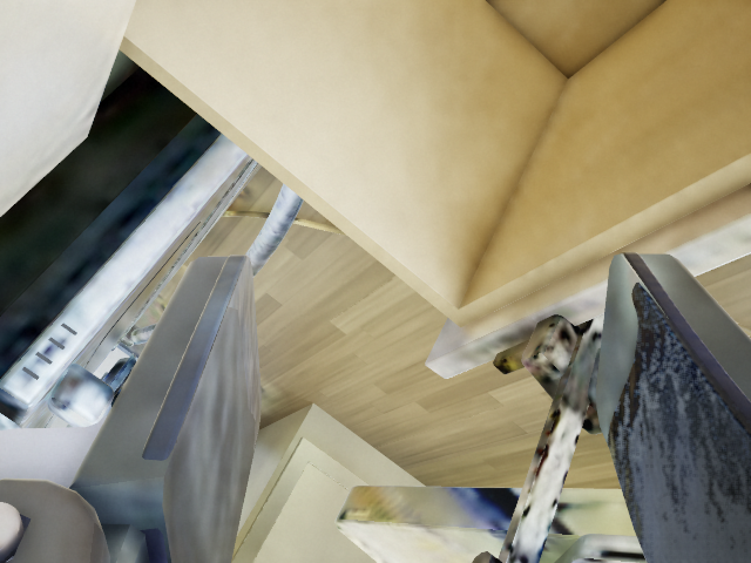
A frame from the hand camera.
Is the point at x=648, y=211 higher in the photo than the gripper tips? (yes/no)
Yes.

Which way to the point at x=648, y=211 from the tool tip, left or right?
right

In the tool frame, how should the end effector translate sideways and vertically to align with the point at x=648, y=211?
Right: 10.9 cm and down: 6.5 cm.

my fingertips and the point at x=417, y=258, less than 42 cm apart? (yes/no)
Yes.

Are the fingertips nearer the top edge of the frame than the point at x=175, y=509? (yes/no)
Yes.

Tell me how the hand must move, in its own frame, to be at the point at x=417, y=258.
Right: 1.7 cm, down: 12.5 cm and forward: 29.9 cm.

